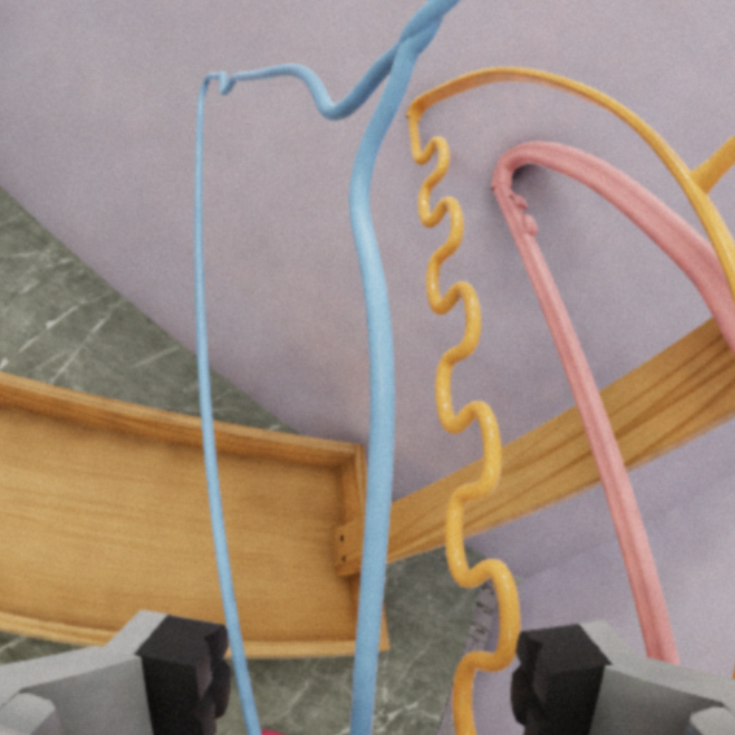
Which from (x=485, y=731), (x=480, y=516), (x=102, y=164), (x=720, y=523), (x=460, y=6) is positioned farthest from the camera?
(x=485, y=731)

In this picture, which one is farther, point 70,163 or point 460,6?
point 70,163

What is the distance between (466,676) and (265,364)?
0.459m

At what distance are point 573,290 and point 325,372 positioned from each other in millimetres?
263

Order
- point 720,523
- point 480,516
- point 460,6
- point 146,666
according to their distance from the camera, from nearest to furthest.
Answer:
point 146,666 → point 460,6 → point 480,516 → point 720,523

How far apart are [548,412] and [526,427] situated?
0.099 ft

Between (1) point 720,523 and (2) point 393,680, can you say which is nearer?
(1) point 720,523

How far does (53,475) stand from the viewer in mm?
430

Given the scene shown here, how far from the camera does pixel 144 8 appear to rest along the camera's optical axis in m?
0.355

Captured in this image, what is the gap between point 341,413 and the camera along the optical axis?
57.4 cm

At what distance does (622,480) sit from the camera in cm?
21.5

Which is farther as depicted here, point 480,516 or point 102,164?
point 102,164

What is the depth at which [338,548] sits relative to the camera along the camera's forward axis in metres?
0.531

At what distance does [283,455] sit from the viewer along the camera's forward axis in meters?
0.561

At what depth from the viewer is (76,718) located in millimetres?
52

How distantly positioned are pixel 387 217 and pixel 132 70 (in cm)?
28.0

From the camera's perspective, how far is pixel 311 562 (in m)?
0.522

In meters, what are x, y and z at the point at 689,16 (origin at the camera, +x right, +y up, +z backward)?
(0.209, 0.217, -0.237)

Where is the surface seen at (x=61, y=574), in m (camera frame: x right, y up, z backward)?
(-0.266, -0.190, -0.387)

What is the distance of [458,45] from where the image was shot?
0.307 metres

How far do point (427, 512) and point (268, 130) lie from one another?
1.106ft

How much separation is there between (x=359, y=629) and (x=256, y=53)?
0.410m

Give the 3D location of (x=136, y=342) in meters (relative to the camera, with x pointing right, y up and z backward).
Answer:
(-0.265, 0.024, -0.568)
